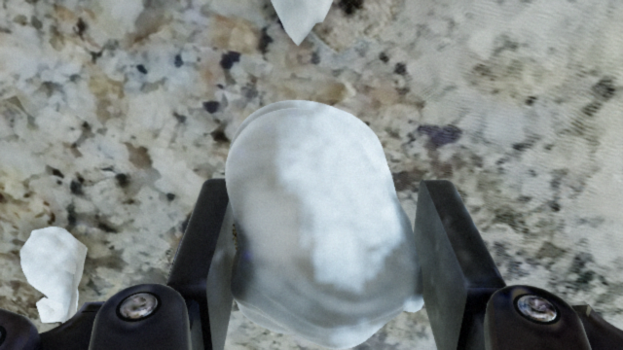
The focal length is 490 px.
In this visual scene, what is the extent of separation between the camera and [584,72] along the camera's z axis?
0.17 metres

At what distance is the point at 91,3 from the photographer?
0.545 feet

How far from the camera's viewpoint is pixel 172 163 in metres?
0.19

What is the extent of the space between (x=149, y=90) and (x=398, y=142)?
0.10 m

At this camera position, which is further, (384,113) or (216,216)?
(384,113)

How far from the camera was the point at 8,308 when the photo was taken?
23.2cm

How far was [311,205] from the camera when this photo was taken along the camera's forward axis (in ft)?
0.26

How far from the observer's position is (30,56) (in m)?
0.17

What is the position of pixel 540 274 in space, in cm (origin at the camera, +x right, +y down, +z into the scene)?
(10.3, 4.5, 21.8)

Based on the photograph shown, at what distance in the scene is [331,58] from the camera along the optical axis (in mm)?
174

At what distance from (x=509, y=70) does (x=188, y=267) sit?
0.472 feet

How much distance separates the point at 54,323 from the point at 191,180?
0.11 m

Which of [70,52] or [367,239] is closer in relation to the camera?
[367,239]

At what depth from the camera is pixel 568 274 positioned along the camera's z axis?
0.22 m

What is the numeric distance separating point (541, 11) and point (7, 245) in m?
0.23

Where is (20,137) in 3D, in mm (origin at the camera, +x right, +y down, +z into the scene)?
(-113, -15, 190)

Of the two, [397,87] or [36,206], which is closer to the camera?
[397,87]

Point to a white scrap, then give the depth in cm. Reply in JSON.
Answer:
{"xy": [43, 261], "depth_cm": 21.0}
